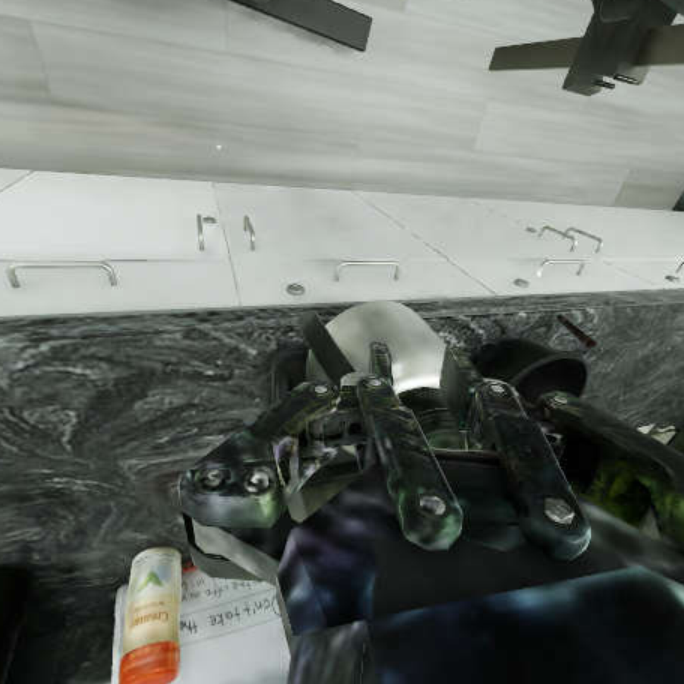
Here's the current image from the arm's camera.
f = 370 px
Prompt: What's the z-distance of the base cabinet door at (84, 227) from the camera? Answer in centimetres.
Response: 61.9 cm

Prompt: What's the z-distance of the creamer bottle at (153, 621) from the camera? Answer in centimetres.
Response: 48.9 cm

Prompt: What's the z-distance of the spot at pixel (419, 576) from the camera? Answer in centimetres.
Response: 6.3 cm

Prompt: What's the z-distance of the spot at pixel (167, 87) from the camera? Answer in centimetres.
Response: 96.7 cm

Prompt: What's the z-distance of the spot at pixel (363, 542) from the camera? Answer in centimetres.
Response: 7.0 cm

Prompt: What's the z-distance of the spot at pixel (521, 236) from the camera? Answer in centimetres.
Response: 93.0 cm

